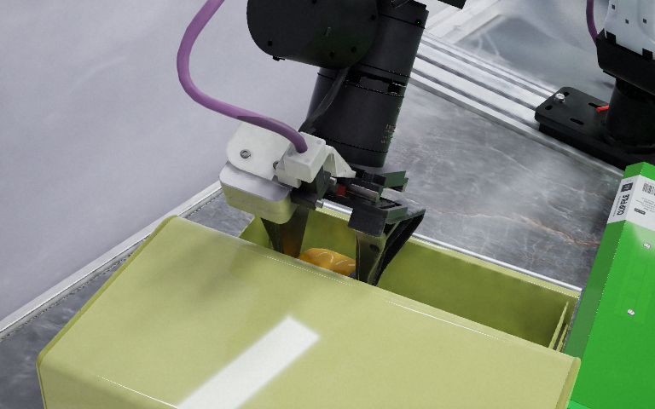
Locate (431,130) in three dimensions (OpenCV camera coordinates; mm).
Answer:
(110, -78, 1078)

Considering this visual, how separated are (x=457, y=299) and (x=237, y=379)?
9.03 inches

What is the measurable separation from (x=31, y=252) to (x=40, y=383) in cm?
33.1

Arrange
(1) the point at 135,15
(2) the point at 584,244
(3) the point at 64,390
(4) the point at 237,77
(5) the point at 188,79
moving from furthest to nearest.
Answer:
(4) the point at 237,77 > (2) the point at 584,244 > (1) the point at 135,15 > (3) the point at 64,390 > (5) the point at 188,79

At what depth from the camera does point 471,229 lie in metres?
0.958

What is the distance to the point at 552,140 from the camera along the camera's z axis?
107.5cm

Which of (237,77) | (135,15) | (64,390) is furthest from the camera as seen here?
(237,77)

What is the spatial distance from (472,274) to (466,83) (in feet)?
1.552

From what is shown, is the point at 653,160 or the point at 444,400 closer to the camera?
the point at 444,400

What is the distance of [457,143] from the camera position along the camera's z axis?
106.3cm

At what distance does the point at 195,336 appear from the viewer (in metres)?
0.586

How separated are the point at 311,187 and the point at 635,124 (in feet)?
1.822

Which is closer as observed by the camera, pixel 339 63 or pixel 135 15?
pixel 339 63

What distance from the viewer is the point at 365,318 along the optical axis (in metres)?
0.603

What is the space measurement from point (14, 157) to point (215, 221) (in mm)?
200

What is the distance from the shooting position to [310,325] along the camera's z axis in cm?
59.7

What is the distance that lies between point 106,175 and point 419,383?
0.454 meters

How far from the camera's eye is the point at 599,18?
4.191 ft

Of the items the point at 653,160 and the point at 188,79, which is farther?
the point at 653,160

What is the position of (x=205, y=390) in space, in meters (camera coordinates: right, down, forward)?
(-0.067, 0.101, 0.555)

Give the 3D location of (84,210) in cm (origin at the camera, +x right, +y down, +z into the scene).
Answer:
(-22.0, 0.6, 92.1)

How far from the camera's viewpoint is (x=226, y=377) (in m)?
0.564

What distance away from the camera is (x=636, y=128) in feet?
3.325
